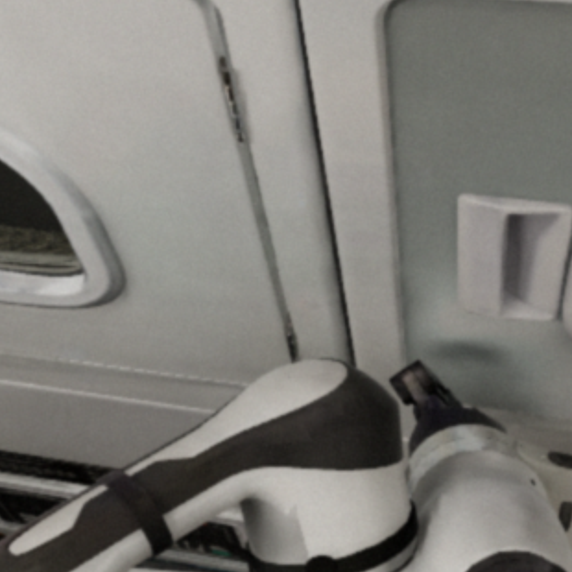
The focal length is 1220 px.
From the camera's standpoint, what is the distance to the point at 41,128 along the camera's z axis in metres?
0.80

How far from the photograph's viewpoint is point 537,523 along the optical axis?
0.65 metres

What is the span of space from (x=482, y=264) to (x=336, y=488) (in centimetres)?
23.9

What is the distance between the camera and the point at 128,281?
0.94m

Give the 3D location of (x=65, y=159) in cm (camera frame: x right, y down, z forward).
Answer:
(-14.6, -8.3, 82.1)

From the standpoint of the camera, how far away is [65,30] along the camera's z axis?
0.71 meters

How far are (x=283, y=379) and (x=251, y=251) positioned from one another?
215 millimetres

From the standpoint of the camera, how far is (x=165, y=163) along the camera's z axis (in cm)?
80.0

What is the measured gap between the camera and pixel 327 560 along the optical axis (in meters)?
0.65

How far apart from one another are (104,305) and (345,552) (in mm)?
402

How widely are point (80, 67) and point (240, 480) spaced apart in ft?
0.89

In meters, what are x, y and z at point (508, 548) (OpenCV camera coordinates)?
(0.115, 0.135, 0.623)

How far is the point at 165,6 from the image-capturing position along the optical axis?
67.7 cm

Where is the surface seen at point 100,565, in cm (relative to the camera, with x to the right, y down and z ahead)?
(-9.2, 13.9, 59.8)

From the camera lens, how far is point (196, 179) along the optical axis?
0.81 m

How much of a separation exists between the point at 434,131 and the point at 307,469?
0.717 feet

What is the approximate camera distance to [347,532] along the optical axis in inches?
25.56
